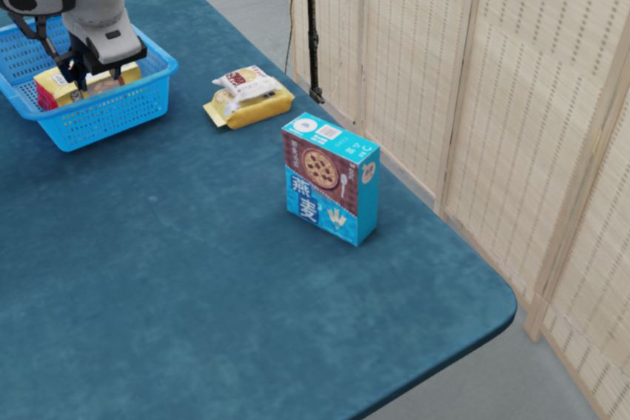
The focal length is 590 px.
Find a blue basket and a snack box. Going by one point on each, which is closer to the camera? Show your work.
Blue basket: at (156, 62), depth ≈ 110.5 cm
Snack box: at (338, 155), depth ≈ 80.1 cm
Comparison: 80.1 < 110.5
Closer to the camera: snack box
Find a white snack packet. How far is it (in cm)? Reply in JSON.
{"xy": [234, 81], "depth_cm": 109.5}
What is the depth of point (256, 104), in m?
1.10
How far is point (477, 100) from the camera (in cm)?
163.6
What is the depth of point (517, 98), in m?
1.47
